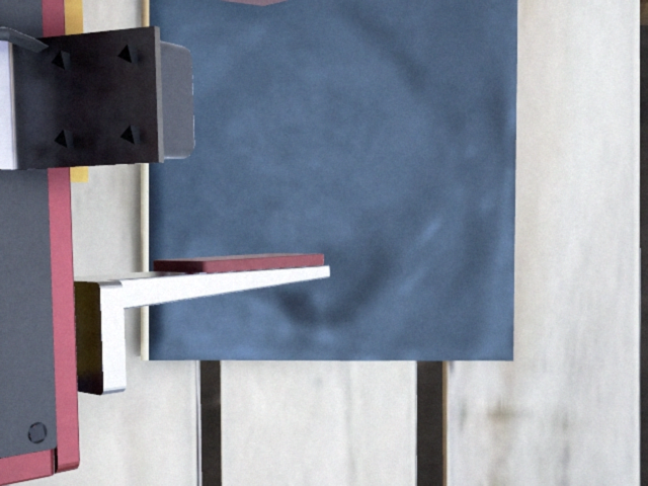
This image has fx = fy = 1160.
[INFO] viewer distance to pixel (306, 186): 36.6 cm
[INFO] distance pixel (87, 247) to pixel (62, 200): 11.4 cm
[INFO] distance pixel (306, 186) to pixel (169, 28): 6.5 cm
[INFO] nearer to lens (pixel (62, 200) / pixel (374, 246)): Pixel (62, 200)
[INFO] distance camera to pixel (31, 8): 24.9 cm
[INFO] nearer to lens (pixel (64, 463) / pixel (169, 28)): Pixel (64, 463)
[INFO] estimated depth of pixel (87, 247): 36.6 cm
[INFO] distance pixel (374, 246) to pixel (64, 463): 14.2 cm
